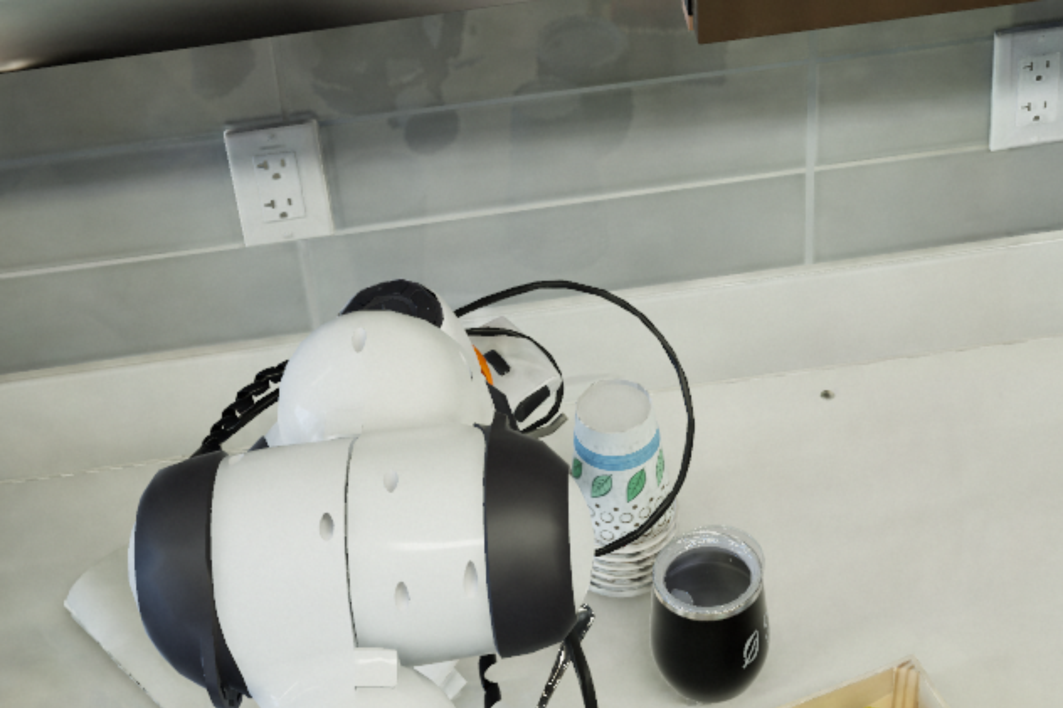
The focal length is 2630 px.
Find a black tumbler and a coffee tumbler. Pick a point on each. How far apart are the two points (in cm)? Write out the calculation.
Black tumbler: pixel (712, 641), depth ≈ 188.6 cm
Coffee tumbler: pixel (705, 555), depth ≈ 191.7 cm
Difference across the image ≈ 5.9 cm
Depth difference = 191.7 − 188.6 = 3.1 cm
Total distance = √(difference across the image² + depth difference²) = √(5.9² + 3.1²) = 6.7 cm
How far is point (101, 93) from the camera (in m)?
1.924
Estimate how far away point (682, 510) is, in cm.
210.1
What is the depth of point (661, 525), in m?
2.006
